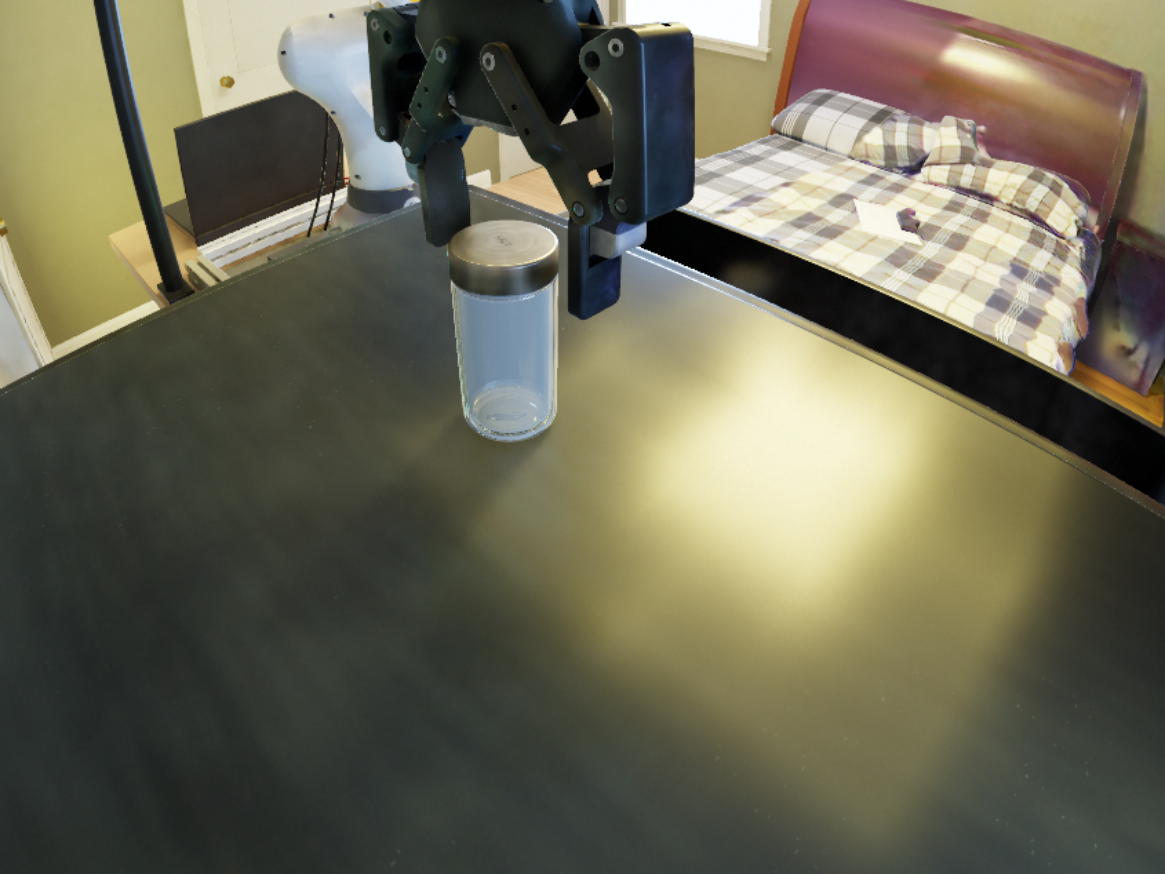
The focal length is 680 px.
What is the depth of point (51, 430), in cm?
32.1
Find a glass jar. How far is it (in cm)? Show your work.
Pixel: (509, 408)
Edges: (459, 362), (556, 358)
Span in pixels = sqrt((556 - 459)**2 + (362 - 358)**2) = 97 px
Actual span ~ 4.2 cm
Depth = focal length * actual span / span in pixels = 680 * 4.2 / 97 = 29.4 cm
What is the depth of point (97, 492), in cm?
28.4
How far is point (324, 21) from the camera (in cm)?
74.5
